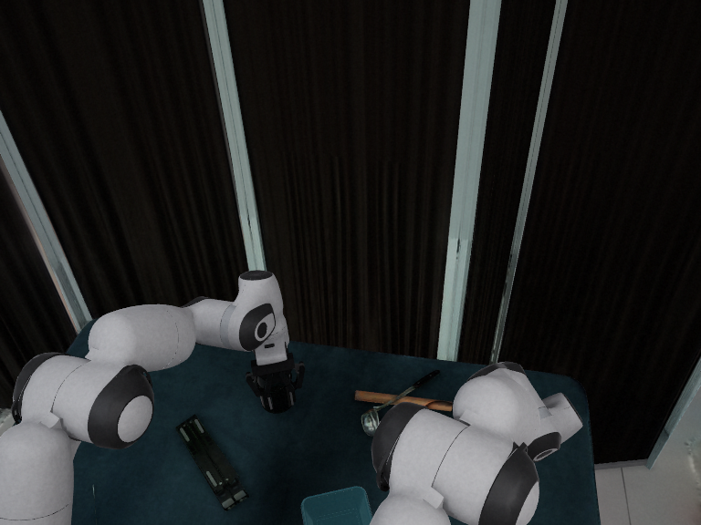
**Range to the silver utensil @ (372, 418)? Answer in cm. Number only.**
152

**What's the depth to the long dark flat slab @ (214, 471)? Answer in cm. Number only.**
145

**If you measured straight from the silver utensil @ (372, 418) to the long dark flat slab @ (214, 471) with a ruler, what would you get? Answer in cm. Number only.**
39

**Need the closer of point (575, 122) and point (307, 71) to the camera.**
point (575, 122)

**between point (45, 219) and point (382, 300) which is further from camera**
point (382, 300)

**How far from the camera would you say point (174, 506) is? Answer in cm. Number only.**
140

**Is it more than 100 centimetres from the camera to point (370, 190)?**
yes

**What depth does the camera see point (679, 257) at? Answer in cm. Number only.**
157

